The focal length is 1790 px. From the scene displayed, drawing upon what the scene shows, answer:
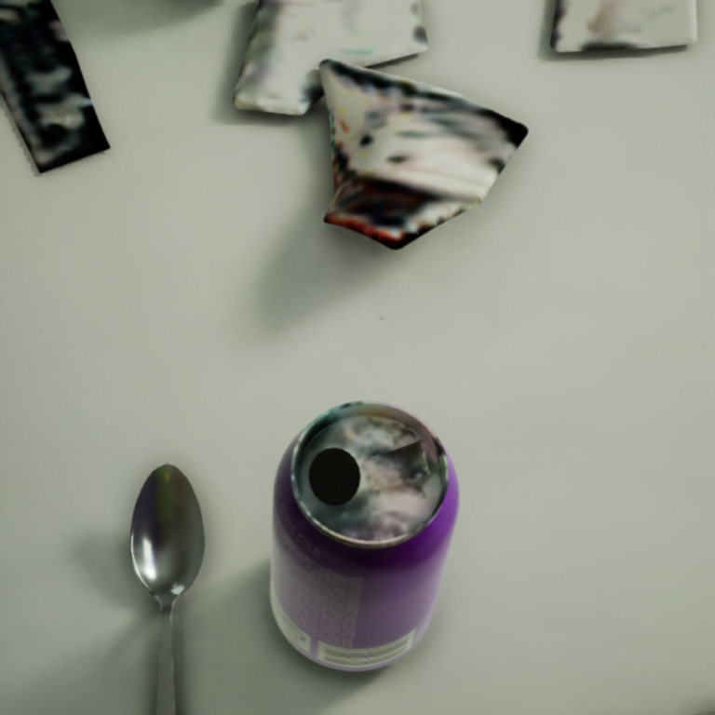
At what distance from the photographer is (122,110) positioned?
0.833m

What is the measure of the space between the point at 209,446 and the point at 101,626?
9.0cm

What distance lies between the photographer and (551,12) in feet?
2.874

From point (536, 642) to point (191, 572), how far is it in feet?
0.464

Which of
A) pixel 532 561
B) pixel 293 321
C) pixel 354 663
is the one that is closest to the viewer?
pixel 354 663

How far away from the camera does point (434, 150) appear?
796 mm

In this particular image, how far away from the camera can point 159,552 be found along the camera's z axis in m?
0.723

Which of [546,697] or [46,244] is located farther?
[46,244]

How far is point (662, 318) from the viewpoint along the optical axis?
0.794 meters

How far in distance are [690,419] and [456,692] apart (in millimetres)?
162

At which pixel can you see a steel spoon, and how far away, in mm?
(161, 503), 725 mm

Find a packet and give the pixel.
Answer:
[390, 131]

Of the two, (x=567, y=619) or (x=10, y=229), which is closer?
(x=567, y=619)

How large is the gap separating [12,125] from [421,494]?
12.48 inches

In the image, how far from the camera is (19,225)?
31.48 inches

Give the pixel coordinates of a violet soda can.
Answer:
(362, 508)

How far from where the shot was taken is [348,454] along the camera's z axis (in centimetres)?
62.2

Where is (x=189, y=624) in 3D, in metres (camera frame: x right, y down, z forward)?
(-0.067, 0.106, 0.713)

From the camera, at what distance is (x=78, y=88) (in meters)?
0.835

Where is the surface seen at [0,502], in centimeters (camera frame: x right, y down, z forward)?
(-14.7, 5.9, 73.4)
